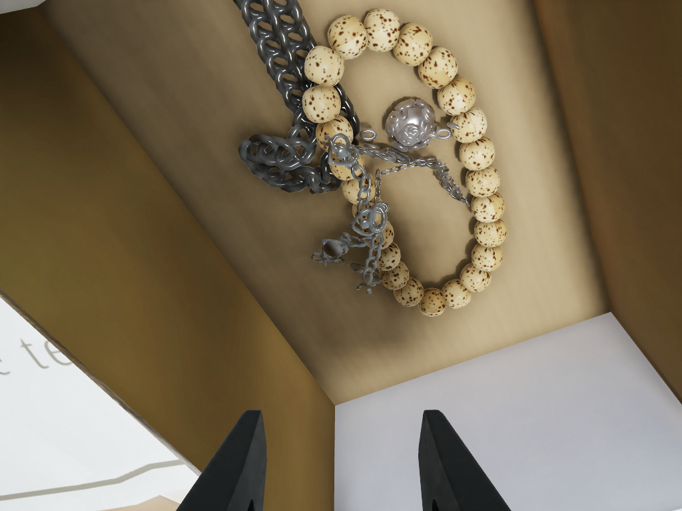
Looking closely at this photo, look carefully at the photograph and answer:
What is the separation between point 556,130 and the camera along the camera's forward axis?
0.14 m

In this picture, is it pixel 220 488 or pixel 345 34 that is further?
pixel 345 34

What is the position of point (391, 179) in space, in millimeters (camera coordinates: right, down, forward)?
(15, -23, 152)

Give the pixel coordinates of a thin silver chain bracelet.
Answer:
[343,150]

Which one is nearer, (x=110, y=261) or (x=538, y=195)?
(x=110, y=261)

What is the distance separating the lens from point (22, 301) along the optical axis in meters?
0.09

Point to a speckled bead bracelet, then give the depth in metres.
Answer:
(322, 102), 0.121 metres

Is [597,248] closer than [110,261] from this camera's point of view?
No

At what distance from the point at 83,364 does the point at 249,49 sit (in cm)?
8.7

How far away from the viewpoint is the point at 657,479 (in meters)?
0.13

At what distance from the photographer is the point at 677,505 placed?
0.420 feet

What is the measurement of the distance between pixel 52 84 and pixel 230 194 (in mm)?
54

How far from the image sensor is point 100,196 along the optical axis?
12.0 cm

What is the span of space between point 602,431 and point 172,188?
0.494 feet

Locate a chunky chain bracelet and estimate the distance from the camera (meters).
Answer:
(279, 26), 0.123 meters

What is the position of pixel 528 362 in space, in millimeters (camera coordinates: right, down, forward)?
(68, 39, 181)

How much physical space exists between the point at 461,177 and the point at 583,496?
9.8cm

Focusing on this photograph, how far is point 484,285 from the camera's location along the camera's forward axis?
0.16m

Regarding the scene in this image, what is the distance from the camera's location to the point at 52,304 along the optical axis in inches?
3.75

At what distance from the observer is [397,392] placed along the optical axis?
0.649 ft
